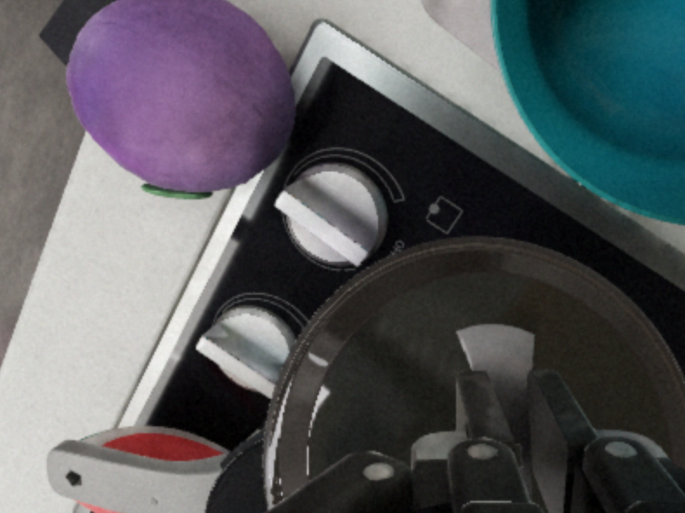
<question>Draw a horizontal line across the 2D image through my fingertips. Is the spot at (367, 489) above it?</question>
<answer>no</answer>
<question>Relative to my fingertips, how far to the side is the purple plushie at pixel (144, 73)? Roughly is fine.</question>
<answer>left: 10cm</answer>
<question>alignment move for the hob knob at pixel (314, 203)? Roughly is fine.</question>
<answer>left: 5cm / up: 3cm</answer>
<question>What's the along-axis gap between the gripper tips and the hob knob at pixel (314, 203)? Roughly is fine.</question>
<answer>11cm</answer>
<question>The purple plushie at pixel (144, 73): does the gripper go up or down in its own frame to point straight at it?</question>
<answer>up</answer>
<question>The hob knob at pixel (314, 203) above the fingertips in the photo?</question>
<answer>yes</answer>
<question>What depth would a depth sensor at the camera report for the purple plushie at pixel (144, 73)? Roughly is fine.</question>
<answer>23cm</answer>
